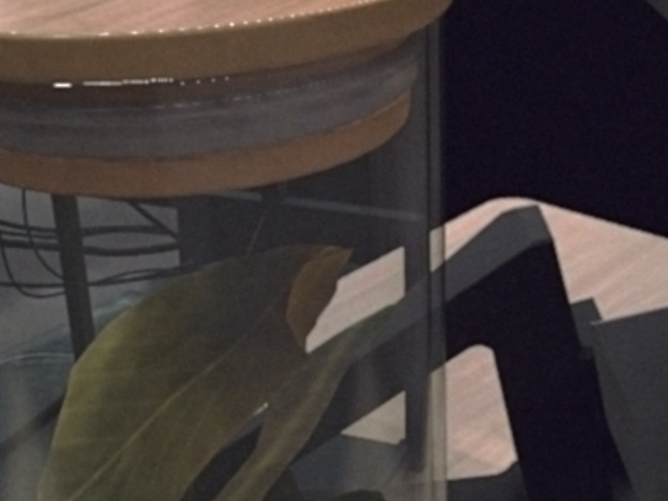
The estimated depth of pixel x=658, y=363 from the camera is 0.17 m.
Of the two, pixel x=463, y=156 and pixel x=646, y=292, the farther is pixel x=463, y=156.
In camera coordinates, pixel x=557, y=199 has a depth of 1.81 m.
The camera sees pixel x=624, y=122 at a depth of 1.71 m.
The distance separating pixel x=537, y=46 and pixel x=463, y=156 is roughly 0.24 m.
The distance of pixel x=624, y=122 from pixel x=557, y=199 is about 0.16 m.
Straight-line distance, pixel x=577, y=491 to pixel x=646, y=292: 0.62 m.
